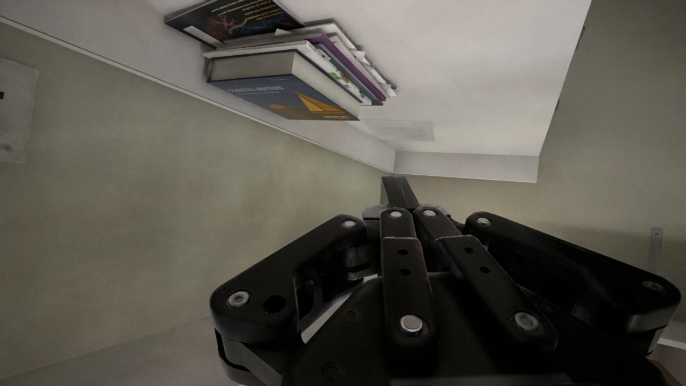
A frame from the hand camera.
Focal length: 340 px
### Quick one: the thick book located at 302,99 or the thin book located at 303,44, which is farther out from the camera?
thick book

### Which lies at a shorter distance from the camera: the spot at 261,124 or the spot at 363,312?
spot at 363,312

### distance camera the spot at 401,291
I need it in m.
0.084

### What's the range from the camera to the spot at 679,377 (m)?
0.981

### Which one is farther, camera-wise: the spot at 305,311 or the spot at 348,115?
spot at 348,115

